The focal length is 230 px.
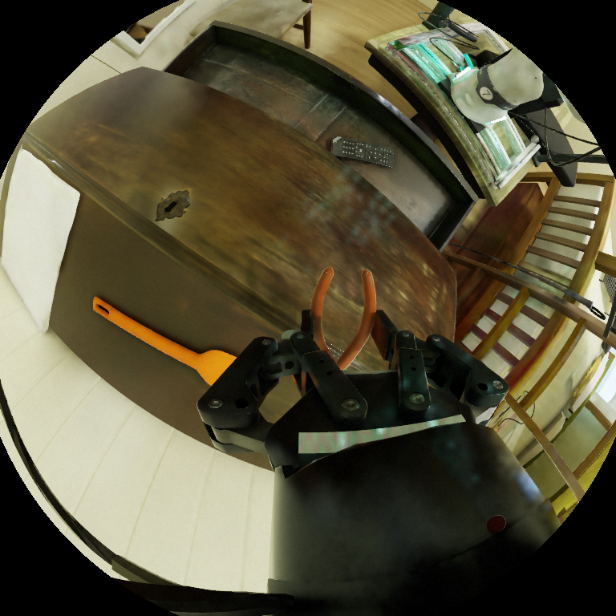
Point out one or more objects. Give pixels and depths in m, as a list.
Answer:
- pliers [370, 288]: 0.153 m
- white rectangular sheet [65, 216]: 0.166 m
- remote control [370, 156]: 0.465 m
- long thin rod [567, 291]: 0.434 m
- spatula scraper [209, 361]: 0.242 m

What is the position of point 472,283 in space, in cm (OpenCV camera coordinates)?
(77.8, -11.5, 88.8)

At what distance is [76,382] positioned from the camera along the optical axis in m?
0.23

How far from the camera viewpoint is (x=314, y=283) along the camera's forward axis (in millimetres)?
265

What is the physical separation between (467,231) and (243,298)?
61.45 inches

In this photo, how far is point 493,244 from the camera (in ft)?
3.18

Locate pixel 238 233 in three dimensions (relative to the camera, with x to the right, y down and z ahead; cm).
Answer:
(-7.7, -8.3, 23.8)

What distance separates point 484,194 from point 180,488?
0.99 meters

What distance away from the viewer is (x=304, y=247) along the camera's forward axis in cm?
27.3

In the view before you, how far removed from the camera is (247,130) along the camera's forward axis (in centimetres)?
29.3

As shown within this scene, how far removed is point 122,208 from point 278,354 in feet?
0.81

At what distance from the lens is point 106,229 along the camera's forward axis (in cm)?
18.5

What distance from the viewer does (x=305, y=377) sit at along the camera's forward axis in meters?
0.10

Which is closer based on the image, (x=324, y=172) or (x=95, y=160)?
(x=95, y=160)

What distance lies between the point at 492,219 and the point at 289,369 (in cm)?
161.2

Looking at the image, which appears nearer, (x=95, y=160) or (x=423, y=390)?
(x=423, y=390)

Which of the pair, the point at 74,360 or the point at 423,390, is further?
the point at 74,360

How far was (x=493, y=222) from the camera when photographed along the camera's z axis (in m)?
1.03
